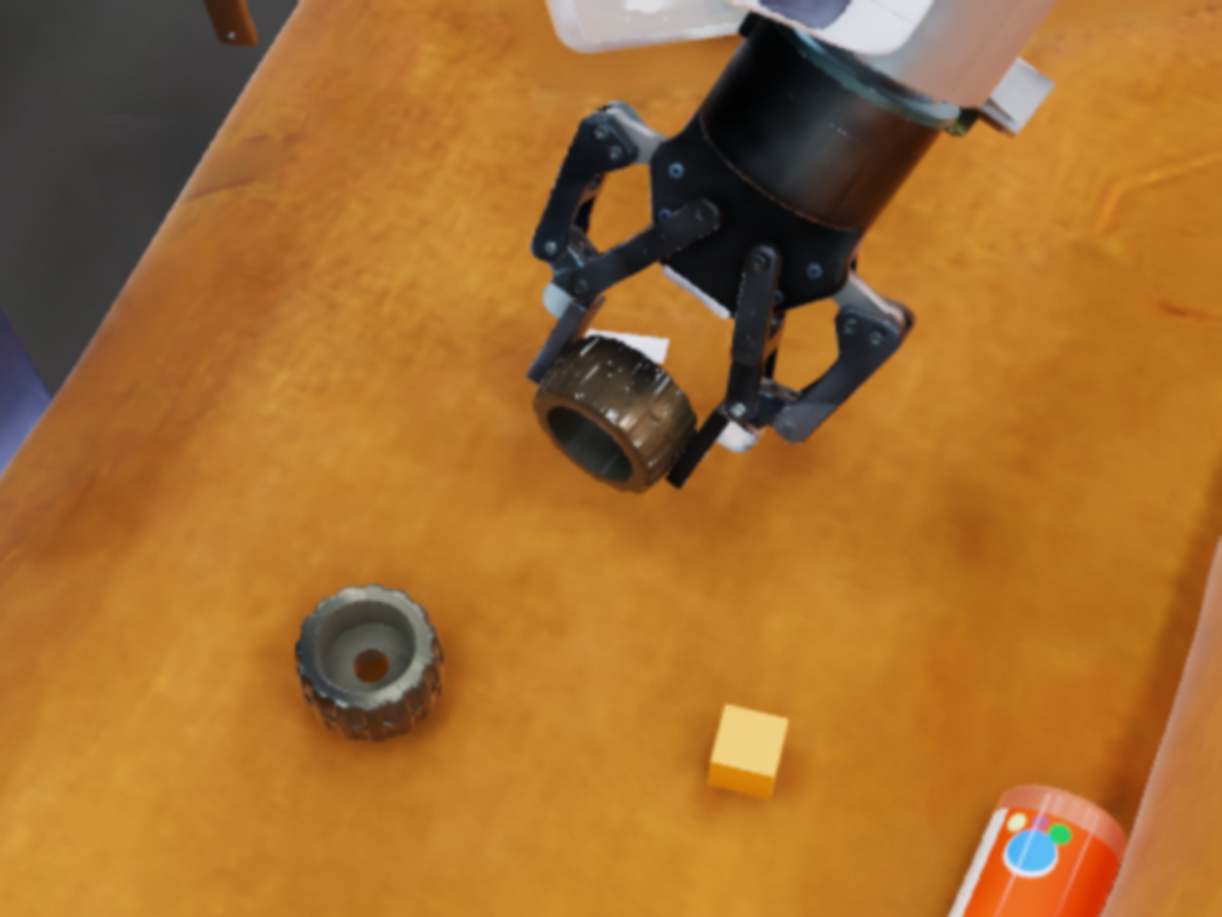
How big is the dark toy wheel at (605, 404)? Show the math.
Actual size ~ 6.0 cm
Opposite edges: (559, 358), (670, 469)
Apparent size = sqrt((670 - 559)**2 + (469 - 358)**2) = 157 px
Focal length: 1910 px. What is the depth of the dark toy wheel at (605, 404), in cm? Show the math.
Depth = focal length * actual size / apparent size = 1910 * 6.0 / 157 = 73.0 cm
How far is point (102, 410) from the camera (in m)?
0.902
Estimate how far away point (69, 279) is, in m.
1.489
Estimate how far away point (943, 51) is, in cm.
60.7
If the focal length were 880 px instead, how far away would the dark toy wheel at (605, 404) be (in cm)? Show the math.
Depth = focal length * actual size / apparent size = 880 * 6.0 / 157 = 33.6 cm
